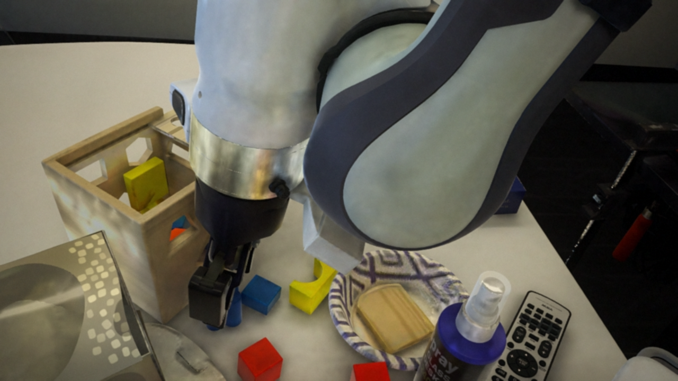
> depth of the yellow block at pixel (149, 177) relative to the red block at pixel (252, 366), how much more
about 103 millimeters
> How far away from the viewer does the blue block at pixel (252, 295) sit?
about 506 millimeters
> How far is the red block at pixel (252, 366) from the yellow block at pixel (149, 177)?
about 240 millimeters
